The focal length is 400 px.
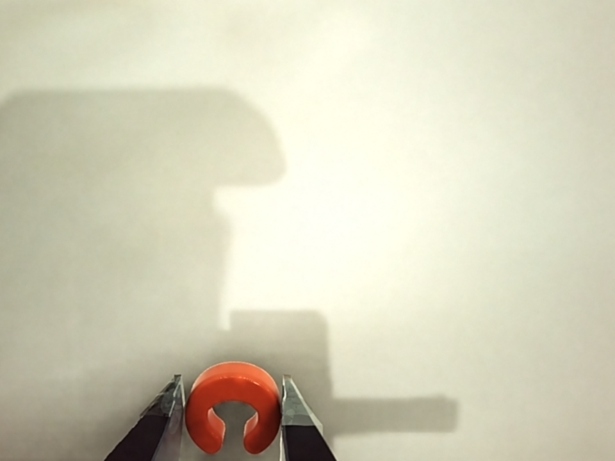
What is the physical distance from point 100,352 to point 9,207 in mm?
50

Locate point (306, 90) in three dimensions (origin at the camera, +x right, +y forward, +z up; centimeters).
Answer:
(0.0, 11.1, 3.8)

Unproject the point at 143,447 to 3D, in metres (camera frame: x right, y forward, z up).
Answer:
(-0.032, 0.075, -0.042)

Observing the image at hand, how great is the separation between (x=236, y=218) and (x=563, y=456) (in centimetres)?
12.6

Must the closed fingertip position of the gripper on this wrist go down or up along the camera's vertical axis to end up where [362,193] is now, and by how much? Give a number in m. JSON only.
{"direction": "up", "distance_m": 0.052}

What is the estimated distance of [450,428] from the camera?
13.0cm

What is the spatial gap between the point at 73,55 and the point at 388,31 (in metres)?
0.085

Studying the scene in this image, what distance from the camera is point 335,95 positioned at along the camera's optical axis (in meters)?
0.112

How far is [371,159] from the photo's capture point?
11.6 centimetres

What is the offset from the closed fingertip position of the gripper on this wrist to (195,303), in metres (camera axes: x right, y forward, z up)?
(-0.015, 0.016, 0.019)

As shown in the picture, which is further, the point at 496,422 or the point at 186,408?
the point at 496,422

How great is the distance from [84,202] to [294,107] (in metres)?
0.065

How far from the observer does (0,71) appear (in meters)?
0.103

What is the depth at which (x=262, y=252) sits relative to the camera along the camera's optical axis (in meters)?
0.117

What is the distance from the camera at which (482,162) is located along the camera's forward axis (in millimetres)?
119

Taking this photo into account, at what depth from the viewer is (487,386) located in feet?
0.423

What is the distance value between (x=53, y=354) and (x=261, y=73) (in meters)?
0.104

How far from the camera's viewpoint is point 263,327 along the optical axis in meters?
0.120

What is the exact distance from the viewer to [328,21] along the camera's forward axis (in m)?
0.109

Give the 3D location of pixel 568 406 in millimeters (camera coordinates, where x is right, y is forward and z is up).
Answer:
(79, 132, -54)

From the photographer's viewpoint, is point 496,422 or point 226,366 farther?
point 496,422

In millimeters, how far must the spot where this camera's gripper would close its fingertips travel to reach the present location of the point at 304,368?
28

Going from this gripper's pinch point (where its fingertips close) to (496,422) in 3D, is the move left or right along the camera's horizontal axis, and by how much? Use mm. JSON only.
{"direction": "right", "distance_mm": 76}
